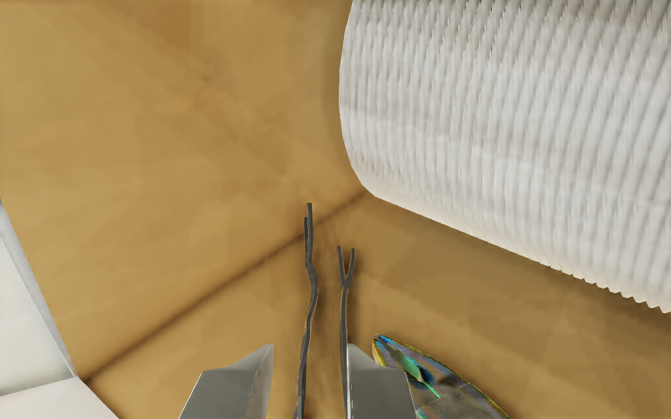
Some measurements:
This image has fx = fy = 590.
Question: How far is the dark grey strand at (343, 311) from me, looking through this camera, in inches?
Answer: around 12.3 in

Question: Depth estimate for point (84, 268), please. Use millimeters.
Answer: around 270 mm

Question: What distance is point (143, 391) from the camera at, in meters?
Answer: around 0.286 m

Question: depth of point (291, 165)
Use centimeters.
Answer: around 35.5 cm

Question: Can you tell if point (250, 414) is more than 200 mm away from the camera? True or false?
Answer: false

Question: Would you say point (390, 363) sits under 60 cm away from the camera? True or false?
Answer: true

